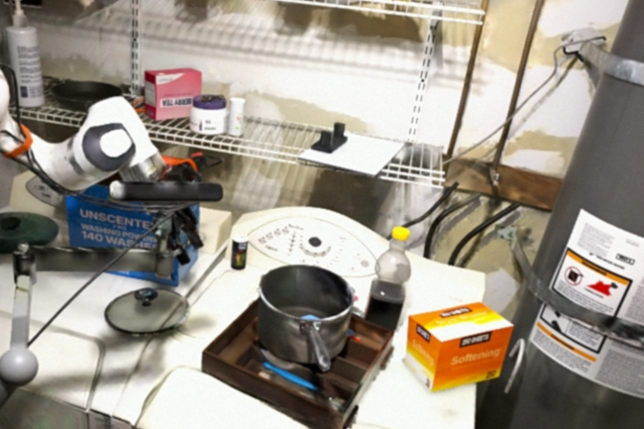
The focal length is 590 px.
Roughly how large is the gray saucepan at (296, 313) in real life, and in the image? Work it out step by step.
Physical span ≈ 18.1 cm
Edges: (258, 305), (348, 324)
Span in the image = sqrt((348 - 258)^2 + (324 - 305)^2) = 92 px
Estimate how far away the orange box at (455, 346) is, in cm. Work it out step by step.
Physical span ≈ 21.6 cm
Edges: (405, 356), (510, 336)
Span in the image = sqrt((510 - 405)^2 + (356 - 336)^2) = 107 px
Distance = focal length * physical span / span in the image = 590 * 21.6 / 107 = 119.1 cm
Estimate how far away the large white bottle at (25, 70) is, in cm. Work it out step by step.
Physical span ≈ 21.1 cm
Edges: (20, 27), (30, 107)
Span in the image = sqrt((30 - 20)^2 + (107 - 27)^2) = 81 px
Distance = focal length * physical span / span in the image = 590 * 21.1 / 81 = 153.7 cm
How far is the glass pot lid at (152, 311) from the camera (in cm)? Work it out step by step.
Physical span ≈ 19.5 cm
Edges: (104, 311), (189, 311)
Span in the image = 189 - 104 = 85 px
Distance = focal length * physical span / span in the image = 590 * 19.5 / 85 = 135.4 cm
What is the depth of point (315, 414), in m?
1.088
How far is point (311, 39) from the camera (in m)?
1.667
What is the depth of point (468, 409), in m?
1.171
